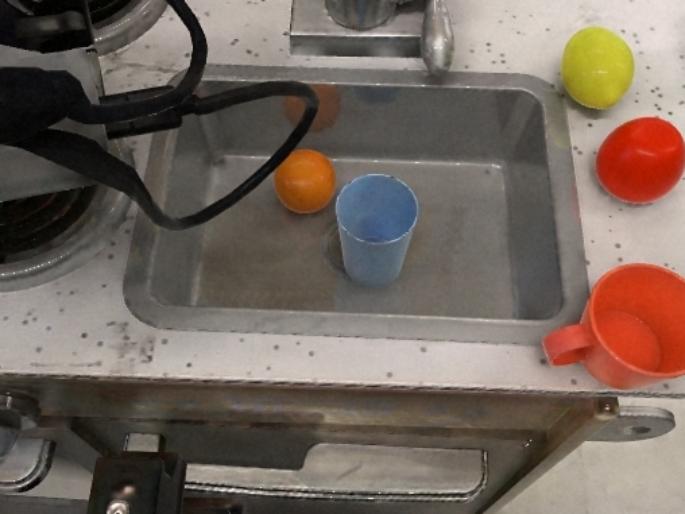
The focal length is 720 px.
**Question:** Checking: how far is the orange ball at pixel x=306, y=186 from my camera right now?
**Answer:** I'd say 18 inches.

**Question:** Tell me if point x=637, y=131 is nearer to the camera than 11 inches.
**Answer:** no

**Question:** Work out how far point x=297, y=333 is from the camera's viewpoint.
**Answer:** Estimated at 15 inches.

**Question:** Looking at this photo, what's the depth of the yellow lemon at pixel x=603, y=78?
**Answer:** 17 inches from the camera.

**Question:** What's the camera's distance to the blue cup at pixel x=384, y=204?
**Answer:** About 18 inches from the camera.

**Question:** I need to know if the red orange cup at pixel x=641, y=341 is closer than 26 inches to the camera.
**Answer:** yes

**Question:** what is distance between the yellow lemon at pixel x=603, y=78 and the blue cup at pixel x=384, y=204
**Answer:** The distance is about 6 inches.

